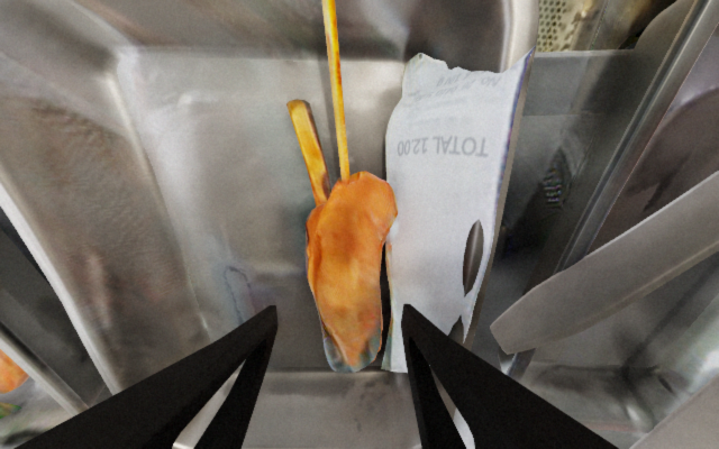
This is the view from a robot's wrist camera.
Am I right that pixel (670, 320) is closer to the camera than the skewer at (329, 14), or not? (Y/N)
N
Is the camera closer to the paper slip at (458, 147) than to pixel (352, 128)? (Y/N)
Y
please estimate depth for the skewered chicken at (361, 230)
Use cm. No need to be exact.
12 centimetres
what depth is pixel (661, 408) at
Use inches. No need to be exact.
7 inches
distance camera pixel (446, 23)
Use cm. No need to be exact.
8 centimetres
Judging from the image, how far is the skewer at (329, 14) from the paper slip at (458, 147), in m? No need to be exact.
0.06 metres
